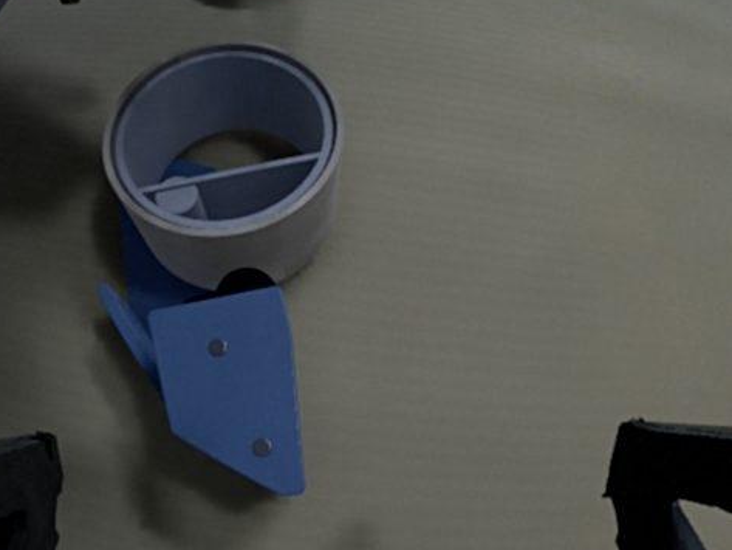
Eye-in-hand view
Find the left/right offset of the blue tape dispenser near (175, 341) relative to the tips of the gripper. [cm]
Left 4.0 centimetres.
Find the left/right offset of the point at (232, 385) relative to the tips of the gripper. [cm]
Left 2.4 centimetres.
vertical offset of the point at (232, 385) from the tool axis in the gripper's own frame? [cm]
Down 1.1 centimetres.
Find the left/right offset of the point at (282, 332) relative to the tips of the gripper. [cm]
Left 1.1 centimetres.
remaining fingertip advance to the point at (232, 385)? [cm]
5.6 centimetres.
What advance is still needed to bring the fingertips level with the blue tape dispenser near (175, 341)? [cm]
6.3 centimetres.
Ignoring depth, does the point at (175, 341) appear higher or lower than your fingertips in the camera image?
Higher.
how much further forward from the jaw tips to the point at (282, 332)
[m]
0.065 metres.
